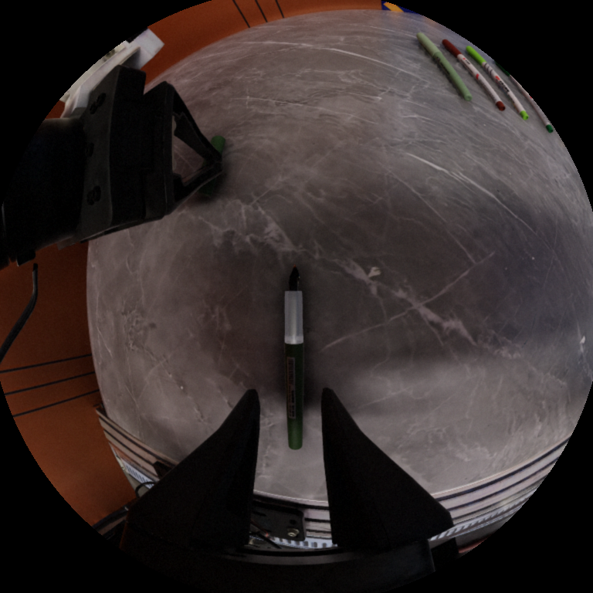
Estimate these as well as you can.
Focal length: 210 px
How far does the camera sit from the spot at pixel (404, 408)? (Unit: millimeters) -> 115 mm
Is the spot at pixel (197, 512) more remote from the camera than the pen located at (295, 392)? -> no
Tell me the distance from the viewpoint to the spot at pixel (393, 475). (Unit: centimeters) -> 3.9 cm
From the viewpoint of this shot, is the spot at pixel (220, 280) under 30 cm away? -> yes
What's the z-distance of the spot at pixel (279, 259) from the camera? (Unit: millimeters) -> 136 mm
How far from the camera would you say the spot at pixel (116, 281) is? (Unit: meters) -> 0.192 m
